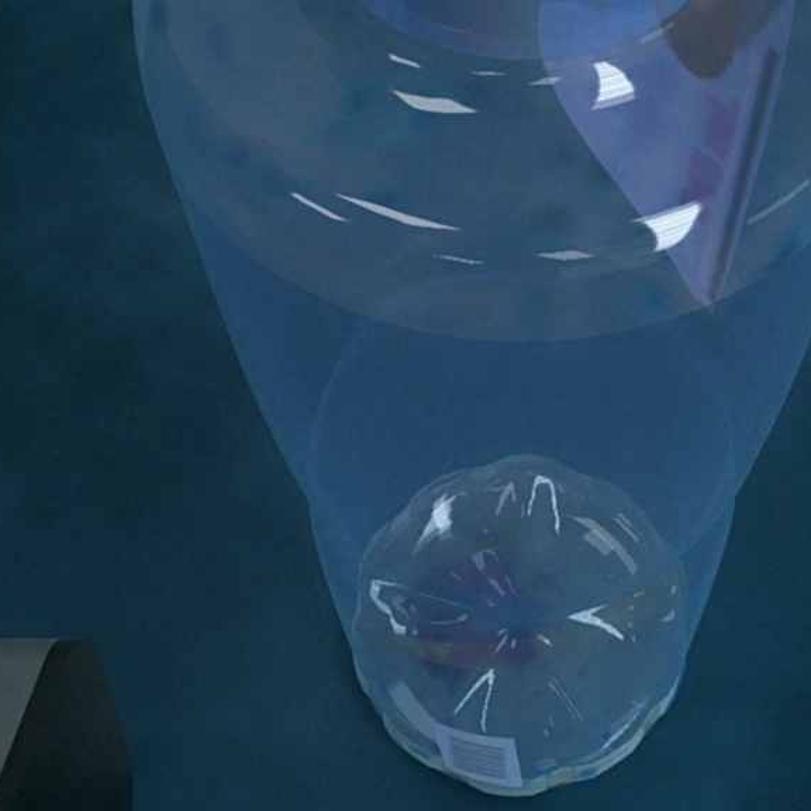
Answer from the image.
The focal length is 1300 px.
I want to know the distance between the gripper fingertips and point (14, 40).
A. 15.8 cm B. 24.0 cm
B
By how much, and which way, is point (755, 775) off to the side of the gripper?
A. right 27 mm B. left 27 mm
A
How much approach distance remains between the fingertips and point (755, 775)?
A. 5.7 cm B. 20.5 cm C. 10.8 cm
A
